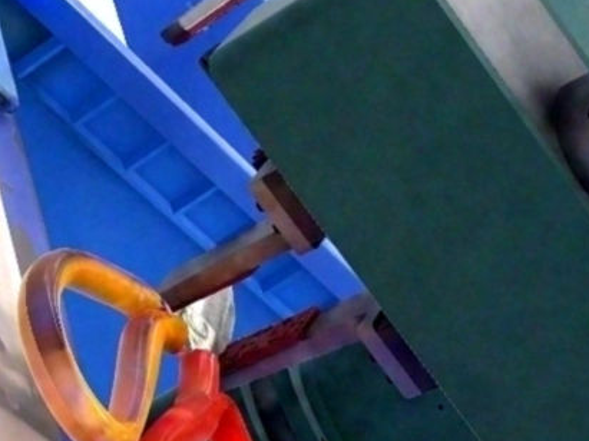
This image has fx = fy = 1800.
Of the point at 86,355 and the point at 440,32, the lower depth value goes to the point at 440,32.
From the camera's viewpoint, the farther of the point at 185,163 and the point at 324,234 is the point at 185,163.
The point at 281,125 has a depth from the camera of 19.0 inches.
The depth gap between the point at 181,367 and the farther point at 17,13 is 25.0 inches.
The segment joining the point at 324,234 and the point at 86,355 has a length of 38.3 inches.
